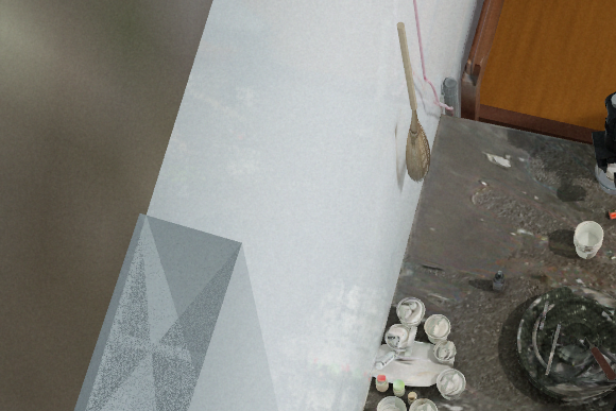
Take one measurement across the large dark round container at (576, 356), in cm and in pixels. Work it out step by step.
True span ≈ 24.7 cm
Opposite edges: (576, 285), (576, 402)
Apparent span = 402 - 285 = 117 px
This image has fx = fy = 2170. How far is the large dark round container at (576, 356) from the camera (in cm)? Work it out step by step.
Depth = focal length · true span / apparent span = 2170 · 24.7 / 117 = 458.1 cm
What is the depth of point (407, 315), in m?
4.51
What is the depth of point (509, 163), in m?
4.68
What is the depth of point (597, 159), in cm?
453.9
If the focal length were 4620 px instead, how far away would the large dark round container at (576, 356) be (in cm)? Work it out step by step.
Depth = focal length · true span / apparent span = 4620 · 24.7 / 117 = 975.3 cm
